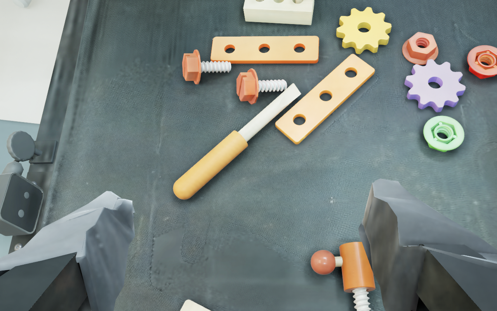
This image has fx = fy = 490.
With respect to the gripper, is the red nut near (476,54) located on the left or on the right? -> Right
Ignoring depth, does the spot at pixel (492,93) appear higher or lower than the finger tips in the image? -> Higher
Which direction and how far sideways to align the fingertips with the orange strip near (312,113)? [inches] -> Right by 2.4 inches
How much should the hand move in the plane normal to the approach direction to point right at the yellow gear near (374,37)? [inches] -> Right by 5.0 inches, down by 2.7 inches
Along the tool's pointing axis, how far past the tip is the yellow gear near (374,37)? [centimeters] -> 39.1 centimeters
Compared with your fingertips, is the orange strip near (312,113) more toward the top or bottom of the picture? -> Top
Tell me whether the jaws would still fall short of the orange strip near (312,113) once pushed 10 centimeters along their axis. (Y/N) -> Y
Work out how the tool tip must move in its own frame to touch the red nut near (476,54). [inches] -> Right by 8.5 inches, down by 3.0 inches, forward by 14.1 inches
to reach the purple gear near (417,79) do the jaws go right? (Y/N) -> Y
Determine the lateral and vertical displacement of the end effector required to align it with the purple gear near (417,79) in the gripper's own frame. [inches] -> Right by 6.3 inches, down by 3.8 inches
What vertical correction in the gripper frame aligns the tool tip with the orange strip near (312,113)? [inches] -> Down by 4.9 inches
